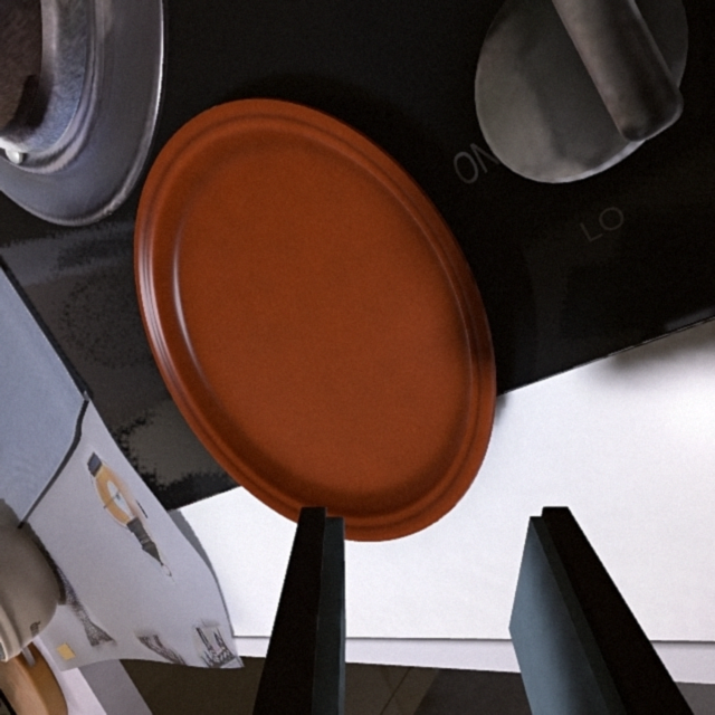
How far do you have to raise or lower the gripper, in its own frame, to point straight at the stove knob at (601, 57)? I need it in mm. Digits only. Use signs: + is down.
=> -82
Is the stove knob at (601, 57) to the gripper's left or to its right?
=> right
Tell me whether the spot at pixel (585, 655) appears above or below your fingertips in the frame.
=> below
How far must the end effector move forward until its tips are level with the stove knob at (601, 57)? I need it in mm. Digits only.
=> 27
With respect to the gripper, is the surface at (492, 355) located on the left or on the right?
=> right
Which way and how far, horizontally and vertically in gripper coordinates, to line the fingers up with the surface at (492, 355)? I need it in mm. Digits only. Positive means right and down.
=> 20, -18
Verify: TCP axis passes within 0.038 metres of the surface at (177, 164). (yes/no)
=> no
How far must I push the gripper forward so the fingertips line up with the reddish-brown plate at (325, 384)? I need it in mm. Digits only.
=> 93
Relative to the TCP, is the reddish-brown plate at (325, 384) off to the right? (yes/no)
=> no
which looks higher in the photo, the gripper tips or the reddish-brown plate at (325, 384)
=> the reddish-brown plate at (325, 384)
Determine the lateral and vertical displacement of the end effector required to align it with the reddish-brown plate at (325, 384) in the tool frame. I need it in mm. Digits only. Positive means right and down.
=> -24, 14
